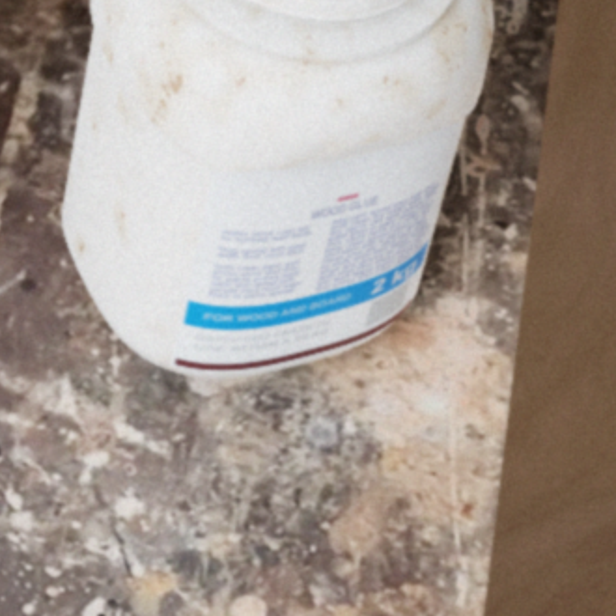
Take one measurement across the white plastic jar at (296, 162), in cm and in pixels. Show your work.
Actual size ≈ 13.4 cm
Edge pixels: (71, 162), (453, 162)
Apparent size = 453 - 71 = 382 px
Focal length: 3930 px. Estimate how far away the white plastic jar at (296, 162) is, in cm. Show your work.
Distance from the camera = focal length · actual size / apparent size = 3930 · 13.4 / 382 = 137.9 cm
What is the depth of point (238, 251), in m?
1.327
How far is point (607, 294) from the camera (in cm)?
219.3
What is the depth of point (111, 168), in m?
1.342
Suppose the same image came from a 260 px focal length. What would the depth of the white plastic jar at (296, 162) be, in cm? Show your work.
Distance from the camera = focal length · actual size / apparent size = 260 · 13.4 / 382 = 9.1 cm
